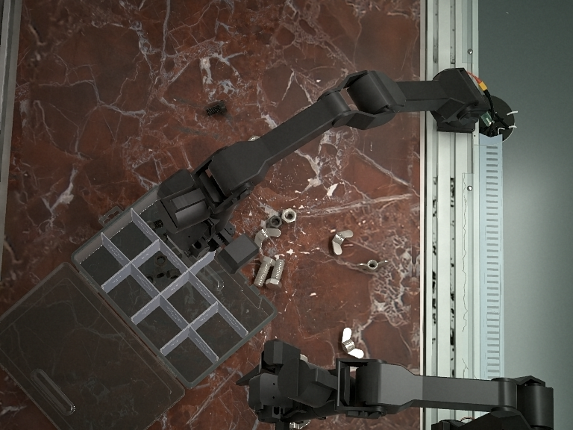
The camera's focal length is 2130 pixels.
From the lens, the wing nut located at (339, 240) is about 3.5 meters away.
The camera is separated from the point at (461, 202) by 3.6 meters.
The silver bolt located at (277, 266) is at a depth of 3.5 meters.
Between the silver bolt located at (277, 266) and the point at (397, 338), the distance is 0.2 meters.
